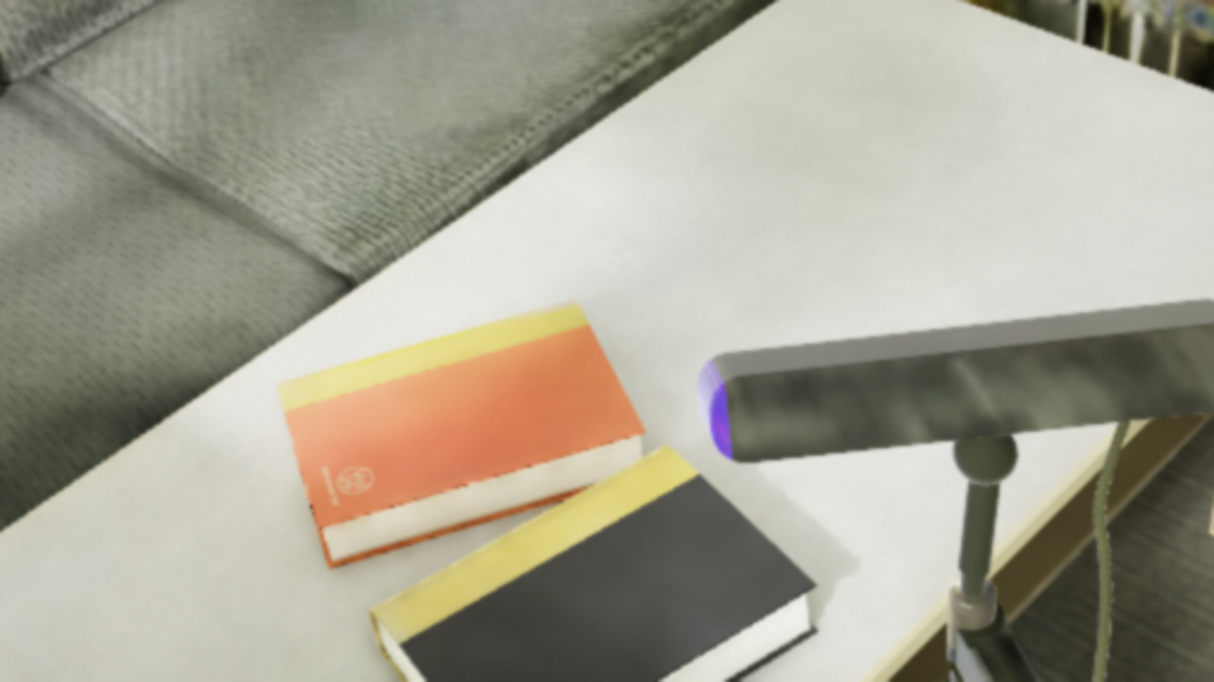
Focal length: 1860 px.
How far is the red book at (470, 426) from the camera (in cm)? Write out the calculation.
Real size ≈ 24.2 cm
Edge pixels: (301, 476), (620, 382)
Size in the image = sqrt((620 - 301)^2 + (476 - 382)^2) = 333 px
Depth = focal length * real size / size in the image = 1860 * 24.2 / 333 = 135.2 cm
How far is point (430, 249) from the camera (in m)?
1.585
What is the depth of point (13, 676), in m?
1.278
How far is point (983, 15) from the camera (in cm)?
174.4
